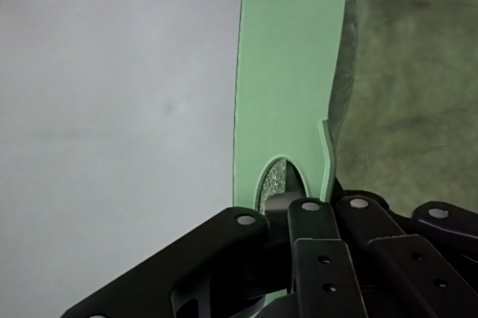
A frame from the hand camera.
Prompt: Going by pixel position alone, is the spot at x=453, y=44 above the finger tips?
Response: yes

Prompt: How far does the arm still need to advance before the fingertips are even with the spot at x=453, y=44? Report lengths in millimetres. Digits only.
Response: 165

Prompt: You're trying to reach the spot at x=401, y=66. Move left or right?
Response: right

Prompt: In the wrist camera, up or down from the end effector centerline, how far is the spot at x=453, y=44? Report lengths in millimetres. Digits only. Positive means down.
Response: -12

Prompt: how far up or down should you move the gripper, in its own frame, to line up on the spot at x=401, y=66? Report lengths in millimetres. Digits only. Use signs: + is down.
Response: -2

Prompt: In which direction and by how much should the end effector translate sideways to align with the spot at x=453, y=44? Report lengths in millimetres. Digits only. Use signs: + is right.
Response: 126

